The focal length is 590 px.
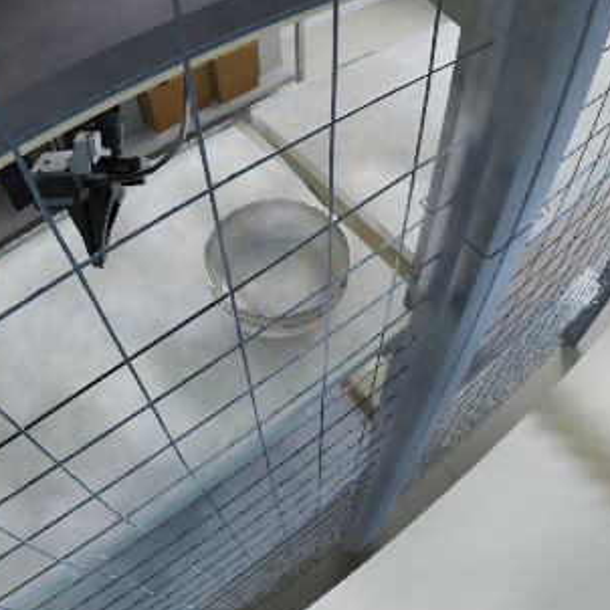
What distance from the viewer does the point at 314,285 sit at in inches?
20.80

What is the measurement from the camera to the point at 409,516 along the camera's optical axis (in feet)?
4.98

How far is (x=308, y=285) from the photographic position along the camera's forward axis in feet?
1.74

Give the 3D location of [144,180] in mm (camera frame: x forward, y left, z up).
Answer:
(549, 155, 119)

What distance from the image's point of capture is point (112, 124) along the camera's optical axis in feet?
1.64

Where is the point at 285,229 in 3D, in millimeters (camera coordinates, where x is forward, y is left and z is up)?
(545, 18, 70)

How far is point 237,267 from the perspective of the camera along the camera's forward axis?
1.750ft

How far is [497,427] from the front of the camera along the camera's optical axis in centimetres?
164.9

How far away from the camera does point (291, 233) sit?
0.55 m

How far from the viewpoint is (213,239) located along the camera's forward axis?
50.9cm

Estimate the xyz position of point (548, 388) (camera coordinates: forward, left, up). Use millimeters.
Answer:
(1709, -748, -261)

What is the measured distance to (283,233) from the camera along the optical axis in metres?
0.55
